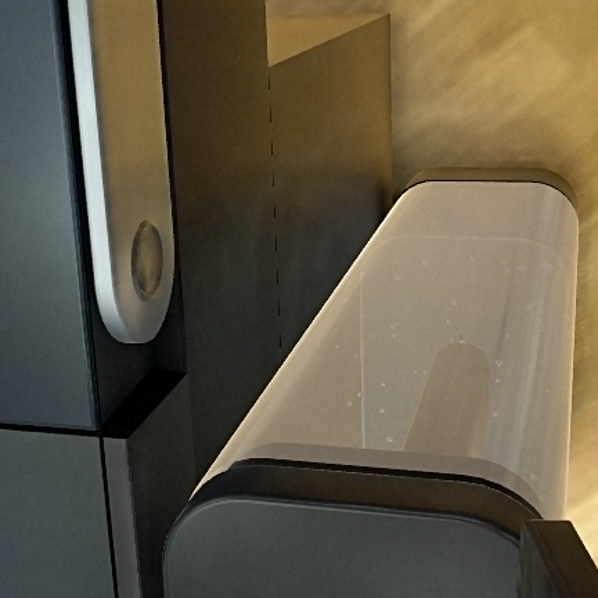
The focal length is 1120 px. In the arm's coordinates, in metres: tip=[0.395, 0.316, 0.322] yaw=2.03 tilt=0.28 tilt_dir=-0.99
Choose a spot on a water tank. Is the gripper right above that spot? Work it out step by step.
Water tank: pixel (418, 386)
Spot straight below the gripper: (462, 142)
Gap right in the picture ≈ 0.017 m (measured parallel to the ground, though from here the point appears left of the landing spot)
Gap up in the picture ≈ -0.010 m
Picture right, in the arm's axes = (cos(yaw), sin(yaw)) = (cos(2.03), sin(2.03)) = (-0.443, 0.896)
Picture up, in the arm's axes = (-sin(yaw), cos(yaw)) = (-0.896, -0.443)
Move = gap right × picture right + gap up × picture up = 0.017 × (-0.443, 0.896) + (-0.010) × (-0.896, -0.443) = (0.001, 0.020) m
New position = tip + move = (0.395, 0.316) + (0.001, 0.020) = (0.396, 0.336) m
Length of the move = √(0.001² + 0.020²) = 0.02002 m
Lined up (within 0.02 m)? 0.02002 ≥ 0.02, so no
